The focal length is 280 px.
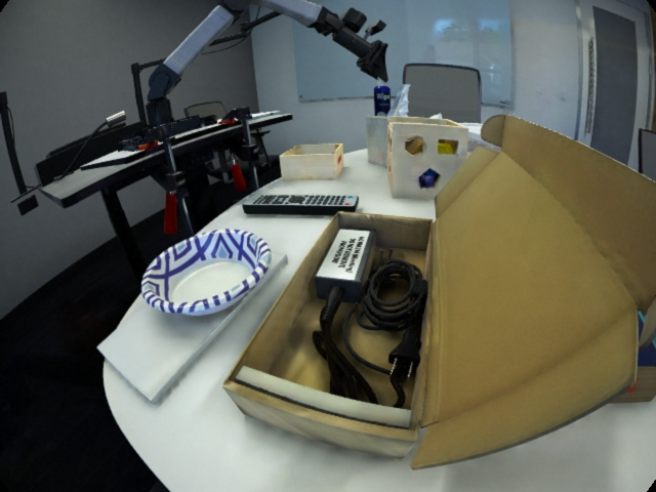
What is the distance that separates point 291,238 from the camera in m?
0.401

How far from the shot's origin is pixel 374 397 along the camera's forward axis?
0.171 metres

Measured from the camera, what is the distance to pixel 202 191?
0.601m

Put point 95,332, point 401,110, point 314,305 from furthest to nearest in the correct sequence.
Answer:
1. point 95,332
2. point 401,110
3. point 314,305

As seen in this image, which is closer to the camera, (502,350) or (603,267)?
(603,267)

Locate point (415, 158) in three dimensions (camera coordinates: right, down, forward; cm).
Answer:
(15.5, -15.5, 45.9)

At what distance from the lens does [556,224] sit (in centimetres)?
12.1

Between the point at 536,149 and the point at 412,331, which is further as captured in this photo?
the point at 412,331

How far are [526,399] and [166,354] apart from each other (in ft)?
0.874

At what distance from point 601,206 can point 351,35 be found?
31.00 inches

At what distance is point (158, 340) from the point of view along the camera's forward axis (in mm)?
226

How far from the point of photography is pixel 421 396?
13.8 cm

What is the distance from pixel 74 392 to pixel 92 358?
0.232 metres

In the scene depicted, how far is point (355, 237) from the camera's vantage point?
32.5 centimetres

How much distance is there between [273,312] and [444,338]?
0.131 meters

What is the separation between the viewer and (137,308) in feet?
0.919

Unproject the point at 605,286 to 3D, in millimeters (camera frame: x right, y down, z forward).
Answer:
(113, 17, 72)
